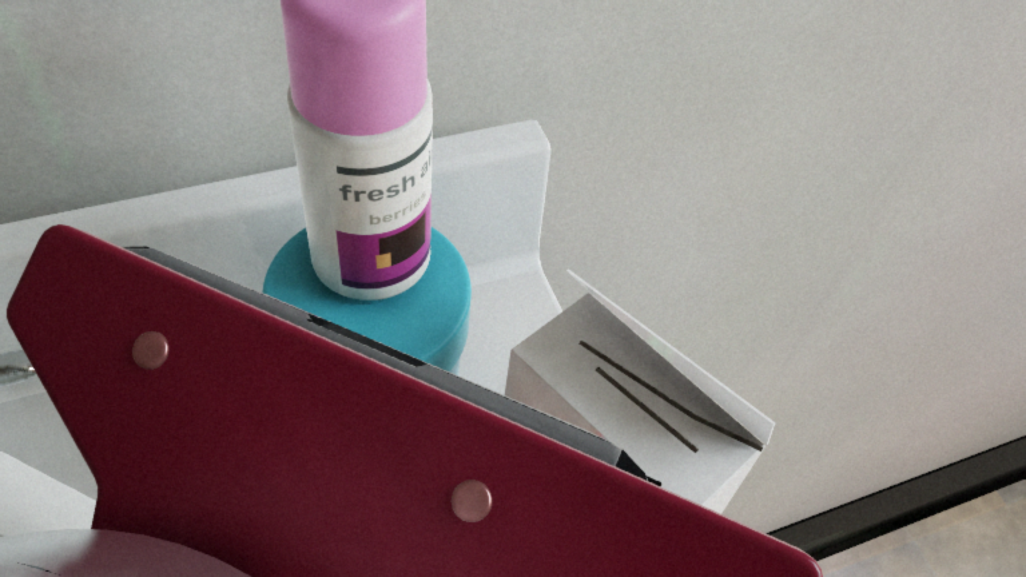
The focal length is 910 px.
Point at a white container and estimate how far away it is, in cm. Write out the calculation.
Pixel: (384, 175)
Edge pixels: (300, 193), (431, 189)
Size in pixels = √((431 − 300)² + (193 − 189)²) = 131 px
Actual size ≈ 3.8 cm
Distance = focal length × actual size / size in pixels = 910 × 3.8 / 131 = 26.4 cm
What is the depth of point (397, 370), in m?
0.112
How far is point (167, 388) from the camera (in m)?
0.113
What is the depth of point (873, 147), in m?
0.500
